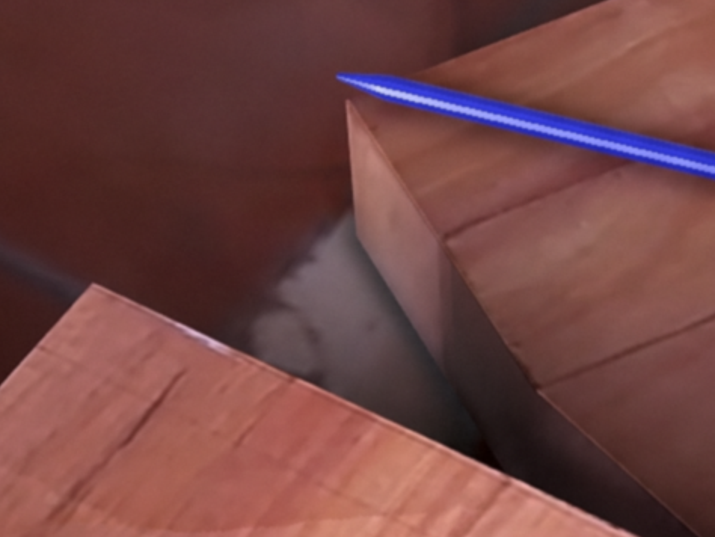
[request] How far is the blue pen at (x=665, y=157) from where the picture was taken? A rough figure will do.
[reply] approximately 83 cm
[request] I need to know if point (x=590, y=145) is closer than 200 cm to the camera.
[reply] yes
[request] what depth is point (x=691, y=325) at
A rough figure will do.
[reply] approximately 80 cm
[request] Give the depth of point (x=507, y=264) relative to the camera. A rough figure will do.
[reply] approximately 81 cm
[request] Which sits closer to the camera, point (x=100, y=494) or point (x=644, y=147), in this frame?
[reply] point (x=100, y=494)
